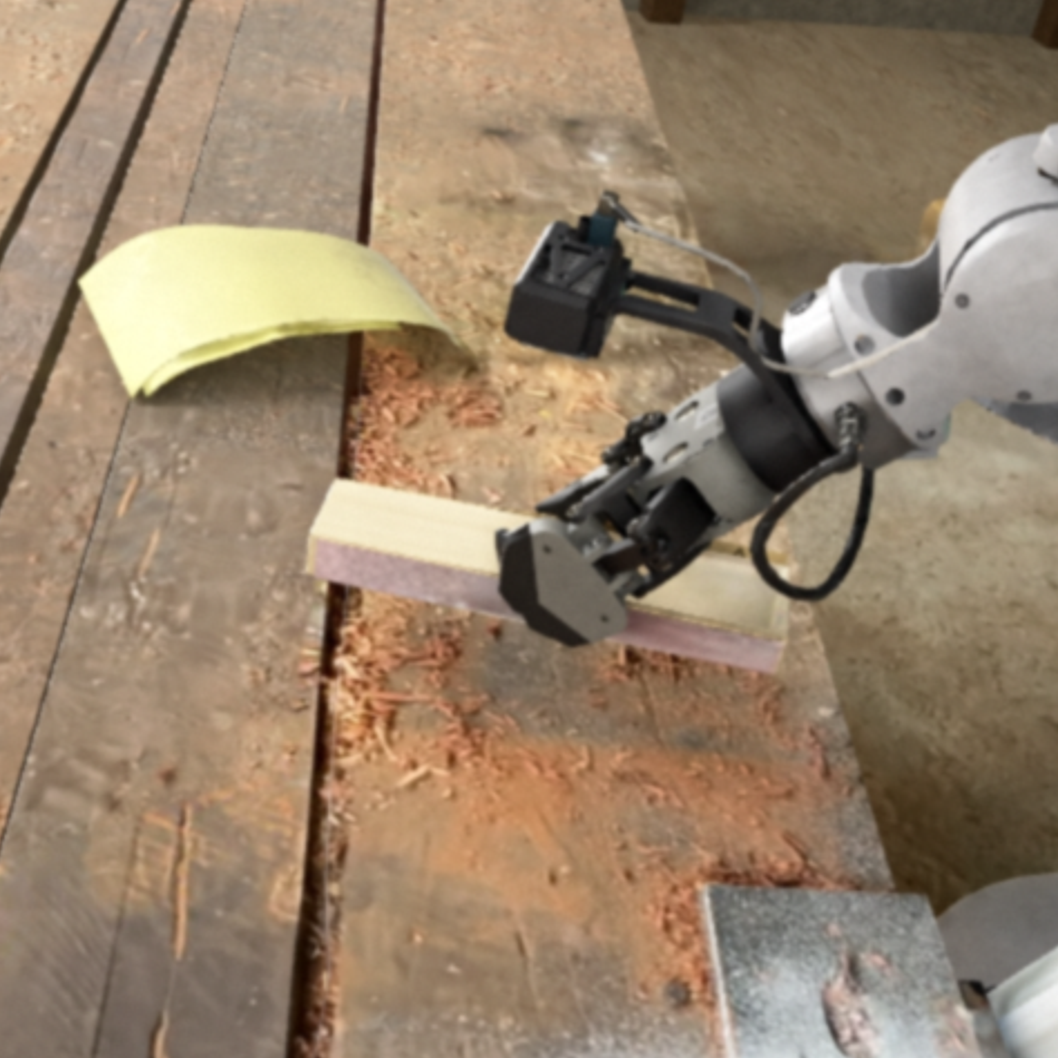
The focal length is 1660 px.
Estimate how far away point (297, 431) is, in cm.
91.8
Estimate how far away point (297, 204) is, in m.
1.160
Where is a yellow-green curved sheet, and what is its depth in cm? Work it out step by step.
Location: (155, 282)
Opposite edges: (96, 319), (407, 282)
Size in pixels = √((407 − 96)² + (319 − 282)²) = 313 px
Actual size ≈ 18.9 cm
Depth = focal length × actual size / size in pixels = 1660 × 18.9 / 313 = 100.2 cm
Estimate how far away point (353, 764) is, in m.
0.711
